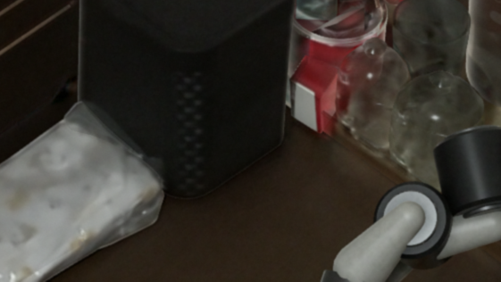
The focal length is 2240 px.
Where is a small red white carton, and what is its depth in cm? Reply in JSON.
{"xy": [306, 109], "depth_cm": 217.3}
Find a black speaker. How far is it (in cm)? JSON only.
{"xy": [190, 106], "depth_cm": 204.1}
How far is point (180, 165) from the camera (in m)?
2.087
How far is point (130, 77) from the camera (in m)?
2.073
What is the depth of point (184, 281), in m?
2.041
